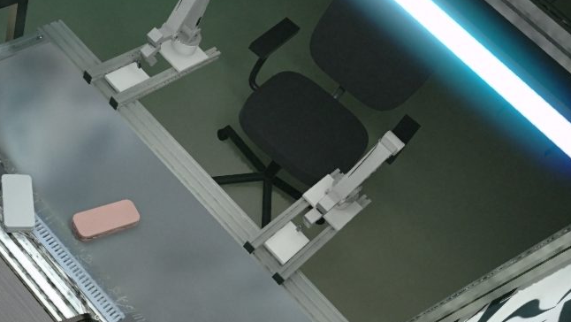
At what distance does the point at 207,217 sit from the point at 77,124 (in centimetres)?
43.0

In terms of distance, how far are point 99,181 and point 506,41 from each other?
1037 mm

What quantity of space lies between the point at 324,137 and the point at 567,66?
1.695 meters

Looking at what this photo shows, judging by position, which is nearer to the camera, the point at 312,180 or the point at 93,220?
the point at 93,220

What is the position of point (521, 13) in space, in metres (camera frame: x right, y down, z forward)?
(0.257, -0.161, 0.752)

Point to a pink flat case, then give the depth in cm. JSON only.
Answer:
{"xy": [101, 218], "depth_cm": 139.4}

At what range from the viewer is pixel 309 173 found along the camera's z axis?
227.1cm

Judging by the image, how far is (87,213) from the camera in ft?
4.536

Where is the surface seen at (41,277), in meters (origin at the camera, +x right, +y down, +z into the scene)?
(-0.545, 0.259, 1.266)

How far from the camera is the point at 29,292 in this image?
1.241 meters

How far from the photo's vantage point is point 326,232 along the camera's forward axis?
170.3cm

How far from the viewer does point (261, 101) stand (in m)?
2.388

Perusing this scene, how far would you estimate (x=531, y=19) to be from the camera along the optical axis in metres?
0.750

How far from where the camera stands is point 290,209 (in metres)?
1.692

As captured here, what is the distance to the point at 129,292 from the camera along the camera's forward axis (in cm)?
134.5

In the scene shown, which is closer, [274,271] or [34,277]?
[34,277]

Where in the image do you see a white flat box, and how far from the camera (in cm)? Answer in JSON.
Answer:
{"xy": [19, 206], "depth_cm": 131.2}

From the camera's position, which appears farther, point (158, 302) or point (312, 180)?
point (312, 180)

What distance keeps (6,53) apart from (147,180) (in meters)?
0.535
